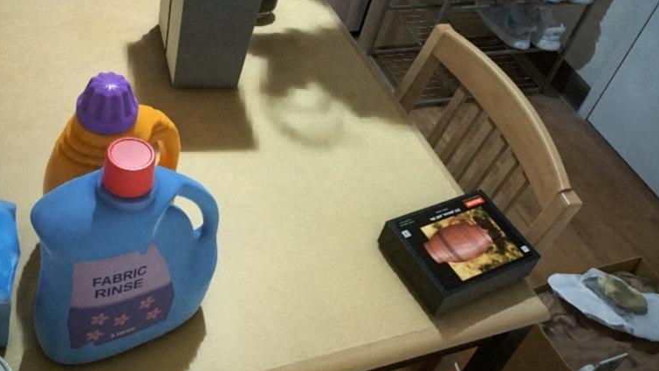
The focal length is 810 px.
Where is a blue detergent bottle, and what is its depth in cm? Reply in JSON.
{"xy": [108, 268], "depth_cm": 86.8}
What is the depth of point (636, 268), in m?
2.136
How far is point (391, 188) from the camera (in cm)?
132.6
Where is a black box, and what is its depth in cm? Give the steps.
Pixel: (469, 267)
Endpoints: (439, 203), (479, 295)
Apparent span = sqrt((479 - 439)^2 + (295 - 203)^2) = 100 px
Actual span ≈ 15.2 cm
Depth = focal length * actual span / apparent span = 810 * 15.2 / 100 = 123.1 cm
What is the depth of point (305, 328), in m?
1.088
